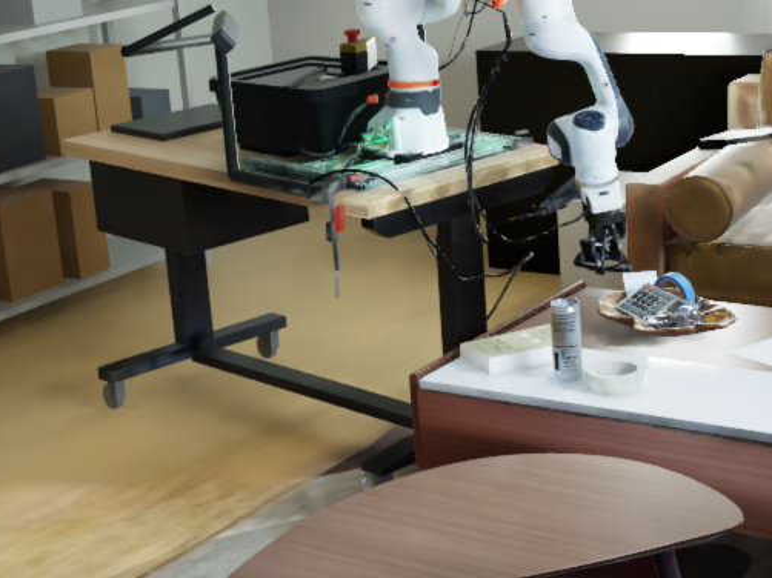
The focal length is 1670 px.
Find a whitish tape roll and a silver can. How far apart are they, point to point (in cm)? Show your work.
Whitish tape roll: at (603, 380), depth ≈ 314.1 cm
Silver can: at (571, 363), depth ≈ 322.8 cm
Gap across the image ≈ 5.6 cm
Depth gap = 322.8 − 314.1 = 8.7 cm
Distance = √(gap across the image² + depth gap²) = √(5.6² + 8.7²) = 10.3 cm
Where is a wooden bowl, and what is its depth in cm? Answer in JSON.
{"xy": [714, 320], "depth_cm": 342.8}
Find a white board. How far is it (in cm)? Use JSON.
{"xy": [663, 400], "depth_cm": 310.2}
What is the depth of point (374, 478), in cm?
372.9
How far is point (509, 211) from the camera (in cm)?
550.6
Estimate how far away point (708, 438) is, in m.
2.97
